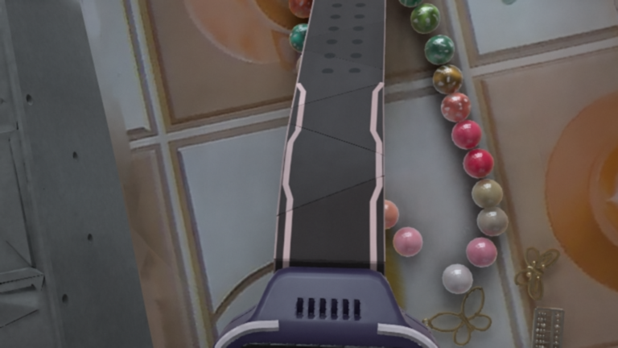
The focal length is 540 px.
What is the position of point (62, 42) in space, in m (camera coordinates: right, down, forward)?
(-0.246, -0.131, 0.537)

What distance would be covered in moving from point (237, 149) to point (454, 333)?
0.304ft

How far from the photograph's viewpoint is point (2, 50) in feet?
1.463

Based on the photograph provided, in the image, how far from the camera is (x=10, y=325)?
0.441m

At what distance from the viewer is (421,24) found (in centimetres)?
16.9

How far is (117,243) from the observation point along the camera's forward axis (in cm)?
57.3

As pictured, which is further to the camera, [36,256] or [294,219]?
[36,256]

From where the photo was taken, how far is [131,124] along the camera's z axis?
183mm

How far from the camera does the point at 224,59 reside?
0.593 feet

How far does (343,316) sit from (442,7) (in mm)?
121

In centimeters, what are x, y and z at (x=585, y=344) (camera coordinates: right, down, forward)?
(8.9, 5.5, 17.3)

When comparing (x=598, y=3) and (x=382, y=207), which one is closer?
(x=382, y=207)

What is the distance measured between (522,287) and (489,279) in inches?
0.43

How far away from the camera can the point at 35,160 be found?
1.468 ft

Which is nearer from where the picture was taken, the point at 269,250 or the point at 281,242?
the point at 281,242

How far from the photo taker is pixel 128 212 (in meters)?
0.182
